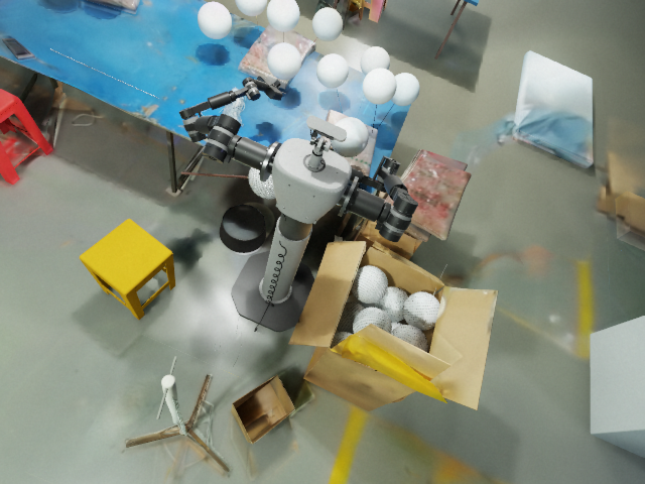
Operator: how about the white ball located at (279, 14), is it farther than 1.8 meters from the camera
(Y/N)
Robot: Y.
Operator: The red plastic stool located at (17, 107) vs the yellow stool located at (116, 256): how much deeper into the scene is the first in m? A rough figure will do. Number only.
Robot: 0.3
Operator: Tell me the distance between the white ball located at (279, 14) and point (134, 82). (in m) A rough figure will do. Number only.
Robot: 0.9
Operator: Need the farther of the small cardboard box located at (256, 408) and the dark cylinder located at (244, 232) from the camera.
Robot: dark cylinder
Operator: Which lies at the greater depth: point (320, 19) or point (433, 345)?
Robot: point (320, 19)
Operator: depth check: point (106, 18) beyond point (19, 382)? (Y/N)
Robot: Y.
